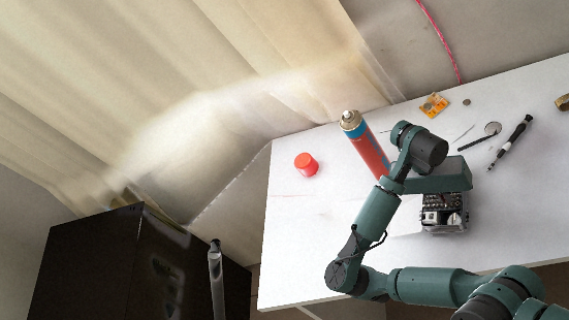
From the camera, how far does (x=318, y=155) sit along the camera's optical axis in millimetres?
1684

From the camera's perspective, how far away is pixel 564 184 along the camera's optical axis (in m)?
1.31

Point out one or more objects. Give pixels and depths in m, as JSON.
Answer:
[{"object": "orange battery blister card", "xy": [438, 105], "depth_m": 1.563}]

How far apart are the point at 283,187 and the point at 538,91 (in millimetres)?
698

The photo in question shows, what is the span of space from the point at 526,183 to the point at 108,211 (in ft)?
4.49

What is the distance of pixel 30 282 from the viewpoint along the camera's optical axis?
2489 millimetres

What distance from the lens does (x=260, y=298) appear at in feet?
5.08

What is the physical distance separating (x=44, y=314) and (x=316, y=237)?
102.2cm

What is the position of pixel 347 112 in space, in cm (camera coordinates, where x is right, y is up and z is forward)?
(14.0, 10.7, 135.3)

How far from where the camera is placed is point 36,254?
8.362ft

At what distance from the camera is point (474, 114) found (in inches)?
59.10

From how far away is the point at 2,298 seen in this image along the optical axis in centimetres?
235.7

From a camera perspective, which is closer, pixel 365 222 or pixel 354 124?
pixel 365 222

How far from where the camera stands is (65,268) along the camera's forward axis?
6.769ft

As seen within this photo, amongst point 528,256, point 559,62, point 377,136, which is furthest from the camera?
point 377,136

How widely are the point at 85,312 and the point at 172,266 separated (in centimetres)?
31.8

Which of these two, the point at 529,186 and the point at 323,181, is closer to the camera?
the point at 529,186

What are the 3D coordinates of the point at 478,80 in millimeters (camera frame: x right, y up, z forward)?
(494, 204, 1543)
